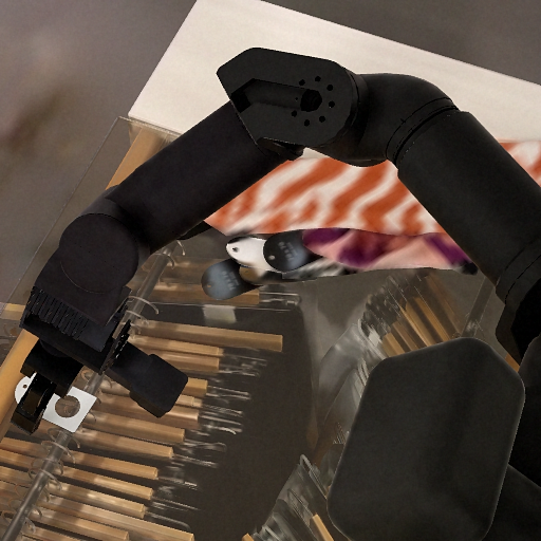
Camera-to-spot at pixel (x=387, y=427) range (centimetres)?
The spot at pixel (x=387, y=427) sits about 109.4 cm away.
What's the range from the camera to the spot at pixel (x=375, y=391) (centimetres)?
Roughly 113.2 cm from the viewpoint.
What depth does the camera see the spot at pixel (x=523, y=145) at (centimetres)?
Roughly 194.6 cm.
